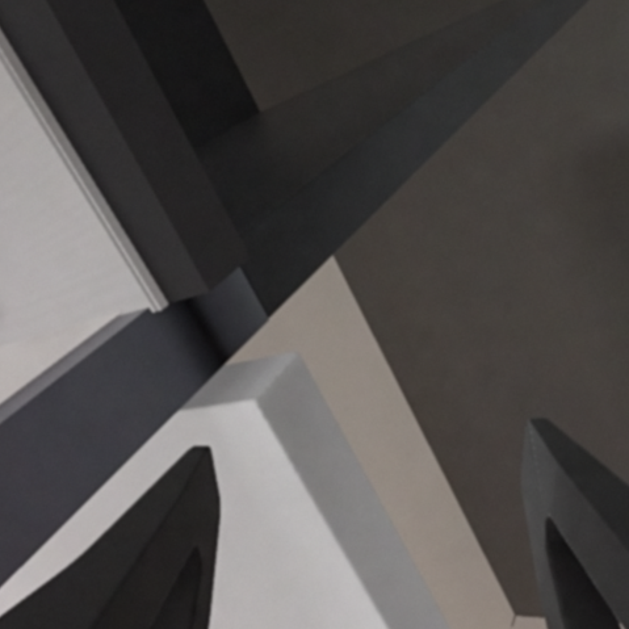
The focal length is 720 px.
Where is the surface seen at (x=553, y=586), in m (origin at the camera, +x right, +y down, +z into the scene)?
(0.033, 0.037, 0.099)

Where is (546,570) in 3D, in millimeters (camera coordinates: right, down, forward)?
(33, 36, 101)

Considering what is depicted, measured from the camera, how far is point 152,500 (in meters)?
0.096

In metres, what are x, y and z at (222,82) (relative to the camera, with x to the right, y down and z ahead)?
(-0.125, -0.325, 0.993)

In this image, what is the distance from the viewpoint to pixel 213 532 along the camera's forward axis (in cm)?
11.5

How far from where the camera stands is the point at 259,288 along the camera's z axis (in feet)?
0.772

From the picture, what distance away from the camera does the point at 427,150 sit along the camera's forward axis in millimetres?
342

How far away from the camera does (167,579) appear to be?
91 mm

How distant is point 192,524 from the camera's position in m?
0.102

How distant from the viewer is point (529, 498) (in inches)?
4.35

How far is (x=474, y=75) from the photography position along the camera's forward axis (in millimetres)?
403

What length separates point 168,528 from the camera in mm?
92
